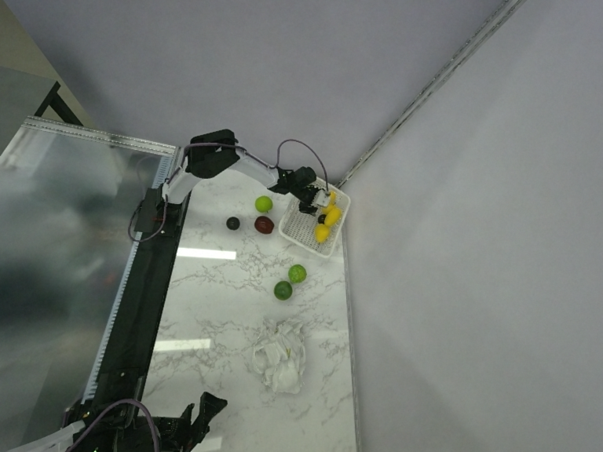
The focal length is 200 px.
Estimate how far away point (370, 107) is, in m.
0.709
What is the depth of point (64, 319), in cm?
59.6
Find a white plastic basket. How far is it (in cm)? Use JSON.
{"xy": [285, 218], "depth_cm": 83.1}
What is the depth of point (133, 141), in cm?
83.8
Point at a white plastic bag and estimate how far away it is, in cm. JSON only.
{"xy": [276, 341], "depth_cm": 64.1}
